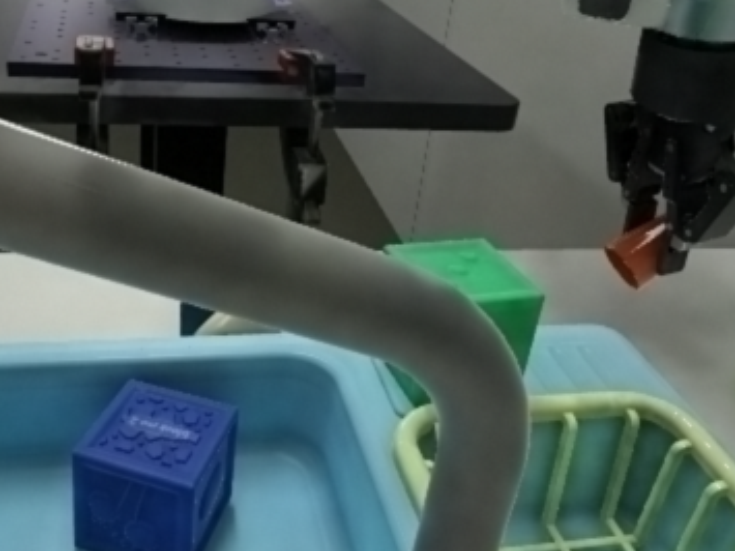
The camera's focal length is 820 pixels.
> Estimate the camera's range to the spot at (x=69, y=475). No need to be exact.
38 cm
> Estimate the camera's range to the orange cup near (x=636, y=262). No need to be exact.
60 cm
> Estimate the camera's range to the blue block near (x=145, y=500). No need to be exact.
32 cm
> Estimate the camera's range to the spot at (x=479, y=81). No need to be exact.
80 cm
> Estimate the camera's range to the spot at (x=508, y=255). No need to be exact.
73 cm
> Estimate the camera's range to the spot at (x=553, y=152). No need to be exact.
142 cm
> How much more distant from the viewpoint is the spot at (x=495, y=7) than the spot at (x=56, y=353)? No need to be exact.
126 cm
